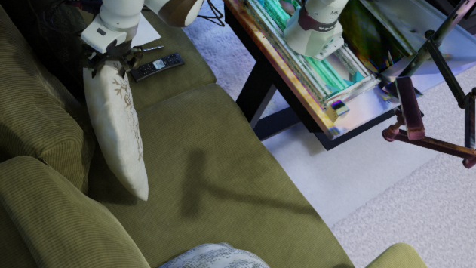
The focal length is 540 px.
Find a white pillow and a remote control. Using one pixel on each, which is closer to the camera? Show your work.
White pillow: pixel (109, 109), depth ≈ 127.0 cm
Remote control: pixel (146, 72), depth ≈ 189.1 cm
Compare the depths: 127.0 < 189.1
Answer: white pillow
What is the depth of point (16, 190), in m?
1.084
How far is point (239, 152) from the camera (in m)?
1.841
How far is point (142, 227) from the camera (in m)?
1.580
